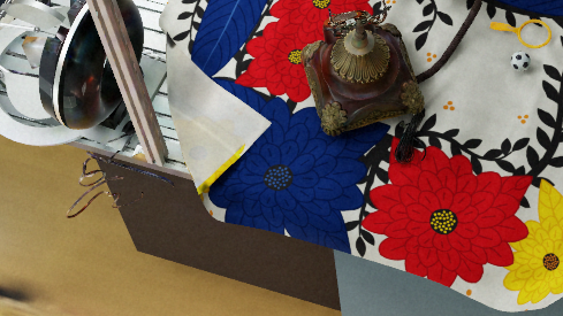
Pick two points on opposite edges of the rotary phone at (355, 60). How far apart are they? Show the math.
Real size ≈ 20.0 cm
Edges: (340, 14), (375, 121)
Size in pixels = sqrt((375 - 340)^2 + (121 - 14)^2) = 113 px
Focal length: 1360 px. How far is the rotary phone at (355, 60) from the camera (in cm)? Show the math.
Distance from the camera = focal length * real size / size in pixels = 1360 * 20.0 / 113 = 240.7 cm
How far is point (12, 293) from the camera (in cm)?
306.5
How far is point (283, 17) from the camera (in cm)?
251.4
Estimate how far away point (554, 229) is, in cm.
226.9
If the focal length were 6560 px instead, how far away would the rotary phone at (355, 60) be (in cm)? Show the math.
Distance from the camera = focal length * real size / size in pixels = 6560 * 20.0 / 113 = 1161.1 cm
